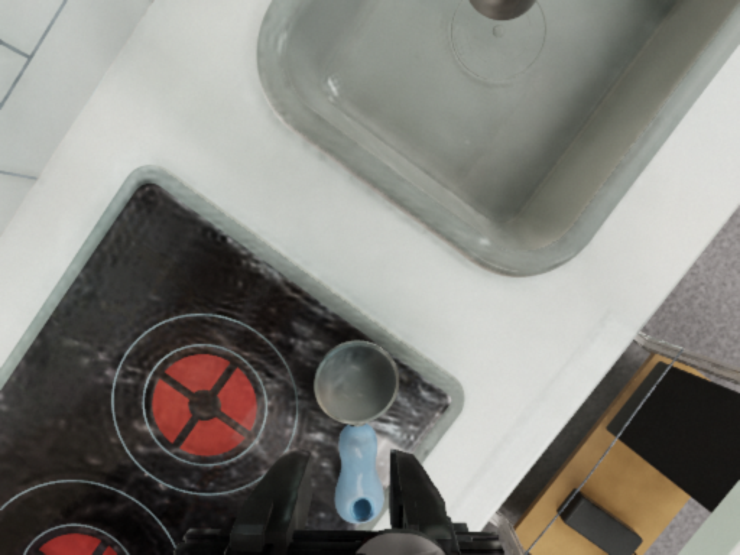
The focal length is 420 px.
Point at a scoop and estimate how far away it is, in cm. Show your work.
Position in the image: (357, 392)
Opposite edges: (356, 341), (356, 522)
Size in pixels = 522 − 341 = 181 px
Physical size ≈ 8.2 cm
Distance from the camera = focal length × physical size / size in pixels = 420 × 8.2 / 181 = 19.0 cm
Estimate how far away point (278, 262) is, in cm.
19.7
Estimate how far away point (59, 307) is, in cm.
20.0
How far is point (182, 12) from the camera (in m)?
0.194
